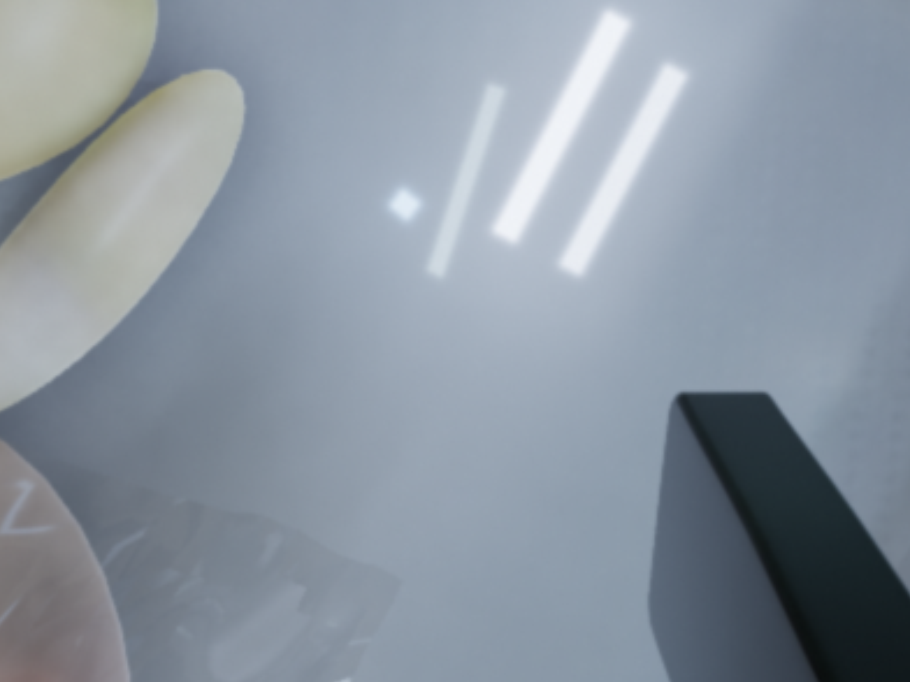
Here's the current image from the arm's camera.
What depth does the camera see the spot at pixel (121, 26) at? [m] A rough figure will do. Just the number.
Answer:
0.14
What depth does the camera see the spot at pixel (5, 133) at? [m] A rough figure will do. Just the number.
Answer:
0.14
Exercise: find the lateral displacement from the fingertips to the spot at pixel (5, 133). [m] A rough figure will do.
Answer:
left 0.04
